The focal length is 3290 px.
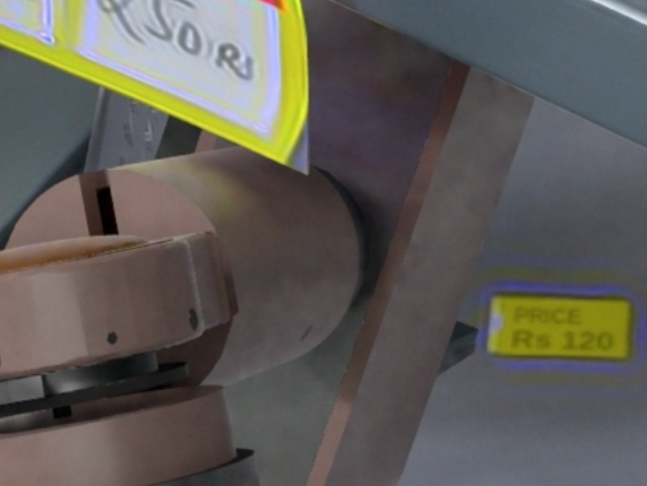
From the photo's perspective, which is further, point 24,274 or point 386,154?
point 386,154

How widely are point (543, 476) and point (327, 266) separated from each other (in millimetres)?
320

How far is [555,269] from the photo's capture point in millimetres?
971

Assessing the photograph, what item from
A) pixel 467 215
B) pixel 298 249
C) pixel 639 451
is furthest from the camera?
pixel 639 451

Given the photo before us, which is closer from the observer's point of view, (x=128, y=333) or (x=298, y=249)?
(x=128, y=333)

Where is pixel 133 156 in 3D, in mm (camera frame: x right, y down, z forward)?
(-55, -25, 959)

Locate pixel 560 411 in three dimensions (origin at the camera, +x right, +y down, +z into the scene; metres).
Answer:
(0.068, 0.048, 0.940)

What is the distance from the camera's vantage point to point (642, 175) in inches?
38.95

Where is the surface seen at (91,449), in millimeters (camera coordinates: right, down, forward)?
(-36, 32, 514)

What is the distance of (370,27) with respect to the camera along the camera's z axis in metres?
0.657

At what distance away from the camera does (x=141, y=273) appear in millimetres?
521

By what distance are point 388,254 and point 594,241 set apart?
0.323m

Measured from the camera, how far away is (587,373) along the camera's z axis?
94.7 cm

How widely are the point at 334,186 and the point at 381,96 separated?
0.020 m

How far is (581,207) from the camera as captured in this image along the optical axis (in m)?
0.984

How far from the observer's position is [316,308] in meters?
0.617

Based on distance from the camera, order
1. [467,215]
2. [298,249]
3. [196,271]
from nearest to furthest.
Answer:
[196,271]
[298,249]
[467,215]

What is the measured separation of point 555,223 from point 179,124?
0.249 meters

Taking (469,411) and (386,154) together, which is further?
(469,411)

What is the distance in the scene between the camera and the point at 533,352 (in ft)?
3.127

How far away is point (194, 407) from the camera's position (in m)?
0.524

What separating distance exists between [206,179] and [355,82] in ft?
0.269
